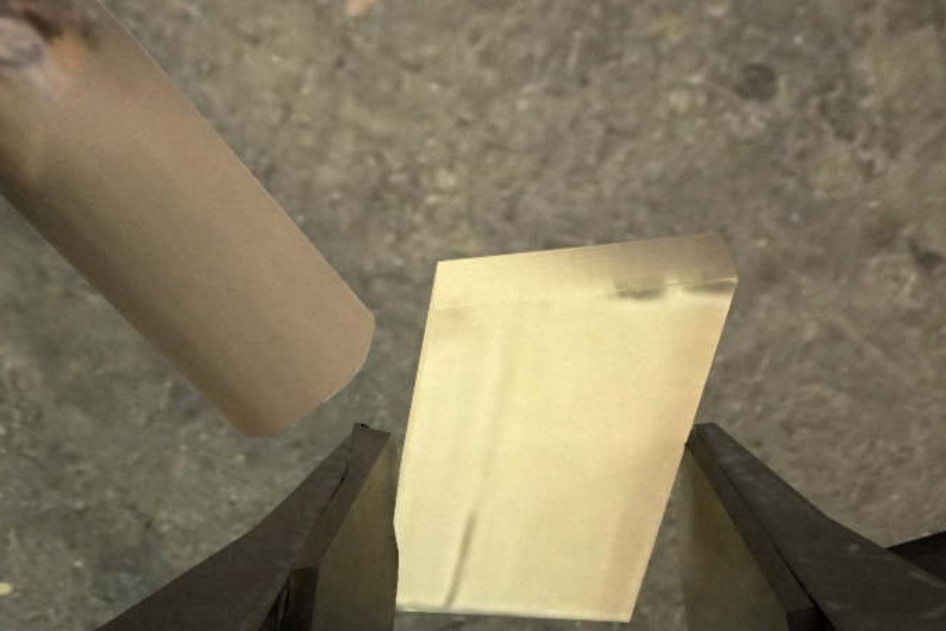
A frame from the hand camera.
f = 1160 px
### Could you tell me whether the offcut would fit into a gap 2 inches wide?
Yes.

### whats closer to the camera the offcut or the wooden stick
The offcut.

